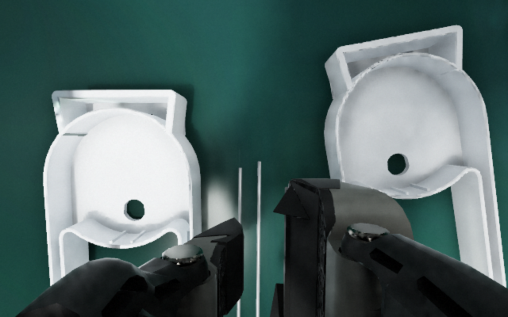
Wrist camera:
**Question:** Report the depth value at the rod near x=259, y=173. I need it in centimetres. Just the number.
**Answer:** 12.7

**Question:** Is the gripper going to be short of point x=402, y=70 even after moving 3 cm in the direction it points? Return a boolean.
**Answer:** false

**Question:** How far away is point x=157, y=120 from the hand's fingertips? I need it in centimetres. Just the number.
**Answer:** 6.4

